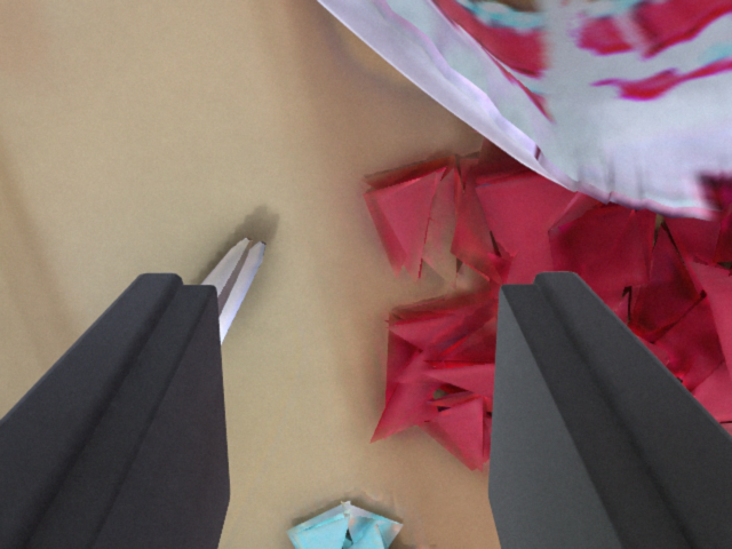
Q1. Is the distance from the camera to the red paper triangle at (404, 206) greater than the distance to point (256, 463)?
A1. No.

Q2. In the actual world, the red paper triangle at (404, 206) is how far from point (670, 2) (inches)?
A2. Around 2.4 in, point to point.

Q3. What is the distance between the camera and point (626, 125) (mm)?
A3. Roughly 114 mm.

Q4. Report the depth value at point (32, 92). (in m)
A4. The camera is 0.162 m from point (32, 92).

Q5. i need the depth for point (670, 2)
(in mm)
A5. Depth: 134 mm.

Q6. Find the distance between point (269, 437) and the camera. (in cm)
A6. Estimated at 19.7 cm.

